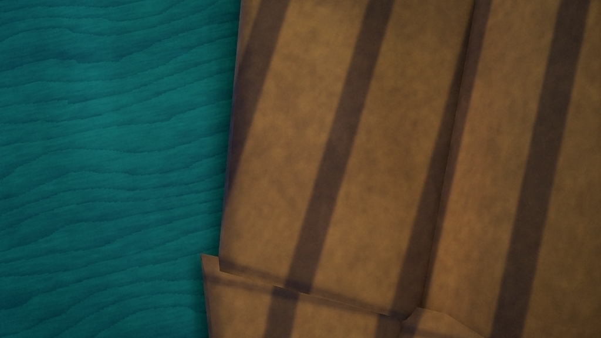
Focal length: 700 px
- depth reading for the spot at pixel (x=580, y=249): 14.1 centimeters.
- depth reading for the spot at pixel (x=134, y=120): 18.2 centimeters.
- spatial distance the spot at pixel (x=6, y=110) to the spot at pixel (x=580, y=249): 14.3 centimeters.
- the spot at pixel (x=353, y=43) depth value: 17.7 centimeters.
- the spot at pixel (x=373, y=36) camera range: 17.7 centimeters.
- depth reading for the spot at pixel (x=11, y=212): 17.6 centimeters.
